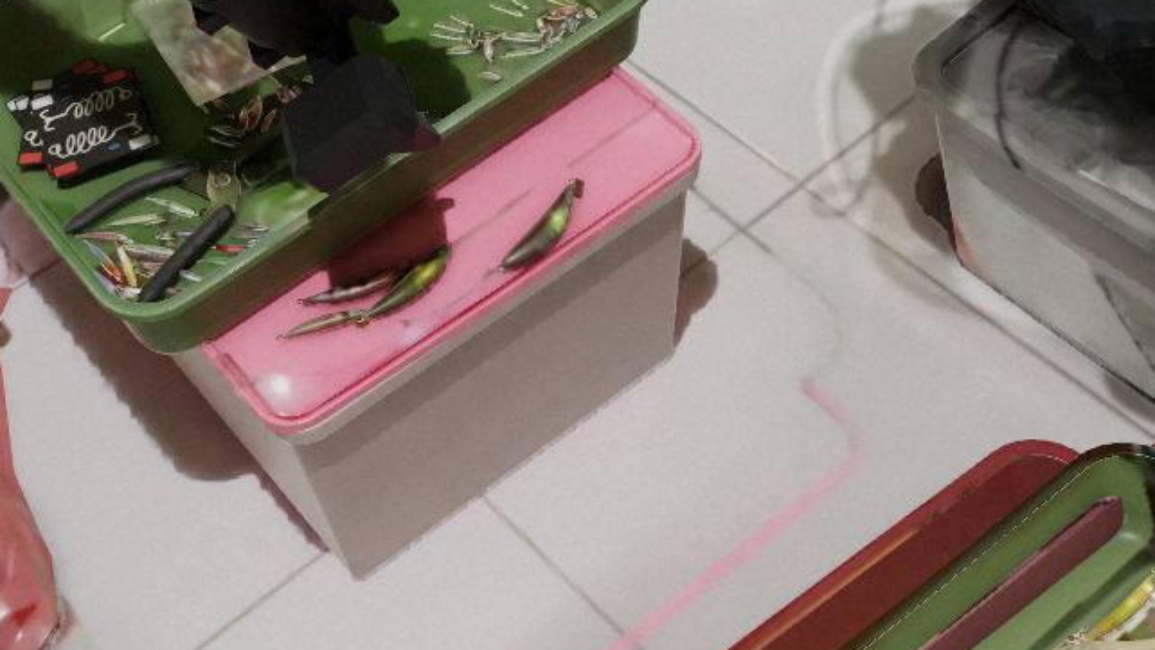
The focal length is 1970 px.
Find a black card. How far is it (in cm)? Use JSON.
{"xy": [71, 123], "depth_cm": 112.5}
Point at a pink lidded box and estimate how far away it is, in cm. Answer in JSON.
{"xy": [429, 454], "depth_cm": 108.2}
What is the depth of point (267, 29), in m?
0.93
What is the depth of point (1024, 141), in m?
1.06
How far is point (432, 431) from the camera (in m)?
1.07
